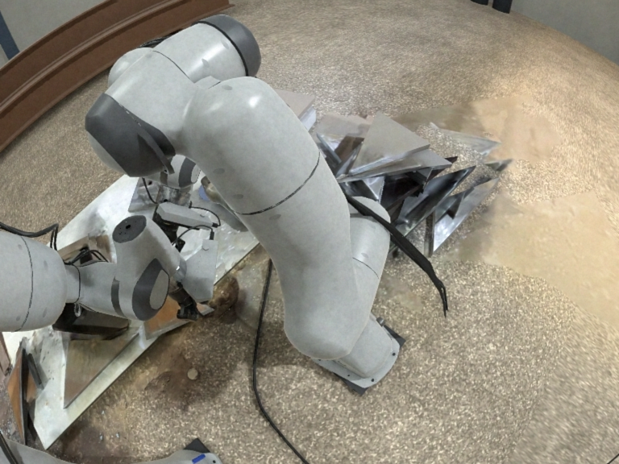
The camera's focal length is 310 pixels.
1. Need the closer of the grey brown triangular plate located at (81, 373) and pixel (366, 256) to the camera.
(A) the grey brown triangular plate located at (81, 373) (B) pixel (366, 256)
(B) pixel (366, 256)
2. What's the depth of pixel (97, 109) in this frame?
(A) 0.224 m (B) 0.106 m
(A) 0.224 m
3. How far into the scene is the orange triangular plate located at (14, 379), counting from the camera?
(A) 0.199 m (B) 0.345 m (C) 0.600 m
(C) 0.600 m
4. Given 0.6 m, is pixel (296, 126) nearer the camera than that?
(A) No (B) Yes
(B) Yes
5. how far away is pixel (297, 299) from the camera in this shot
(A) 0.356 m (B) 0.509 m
(A) 0.356 m
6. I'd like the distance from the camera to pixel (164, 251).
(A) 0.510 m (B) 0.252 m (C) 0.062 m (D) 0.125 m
(A) 0.510 m
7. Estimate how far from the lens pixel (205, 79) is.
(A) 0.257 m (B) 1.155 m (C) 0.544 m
(A) 0.257 m
